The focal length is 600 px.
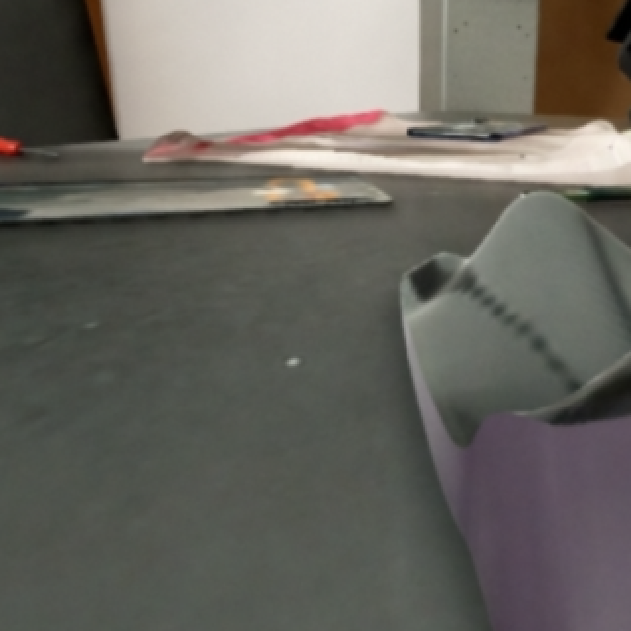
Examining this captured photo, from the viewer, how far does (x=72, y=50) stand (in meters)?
0.847

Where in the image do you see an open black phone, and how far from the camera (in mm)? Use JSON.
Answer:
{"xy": [430, 131], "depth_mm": 418}

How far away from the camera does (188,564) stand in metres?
0.065

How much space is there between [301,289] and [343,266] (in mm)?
19

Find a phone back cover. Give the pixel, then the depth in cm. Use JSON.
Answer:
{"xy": [353, 186], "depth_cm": 25.1}

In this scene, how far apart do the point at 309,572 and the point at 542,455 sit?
1.05 inches

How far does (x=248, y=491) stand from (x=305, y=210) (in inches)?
6.04

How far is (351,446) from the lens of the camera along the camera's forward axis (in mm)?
80

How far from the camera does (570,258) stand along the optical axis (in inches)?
3.56

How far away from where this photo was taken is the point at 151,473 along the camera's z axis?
80 millimetres

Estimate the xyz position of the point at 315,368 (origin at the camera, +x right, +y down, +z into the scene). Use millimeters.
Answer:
(2, 8, 101)

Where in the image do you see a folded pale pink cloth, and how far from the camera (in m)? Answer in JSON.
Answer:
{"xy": [608, 153], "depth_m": 0.249}

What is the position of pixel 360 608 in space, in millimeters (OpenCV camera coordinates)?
(5, 25, 57)

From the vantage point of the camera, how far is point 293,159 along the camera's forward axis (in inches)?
12.44

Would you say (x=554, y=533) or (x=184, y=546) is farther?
(x=184, y=546)

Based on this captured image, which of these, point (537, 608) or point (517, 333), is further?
point (517, 333)

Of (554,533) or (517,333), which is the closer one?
(554,533)

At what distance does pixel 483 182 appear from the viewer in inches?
10.44

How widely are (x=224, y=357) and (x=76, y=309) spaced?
4.1 cm

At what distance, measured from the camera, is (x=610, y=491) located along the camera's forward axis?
0.134 ft
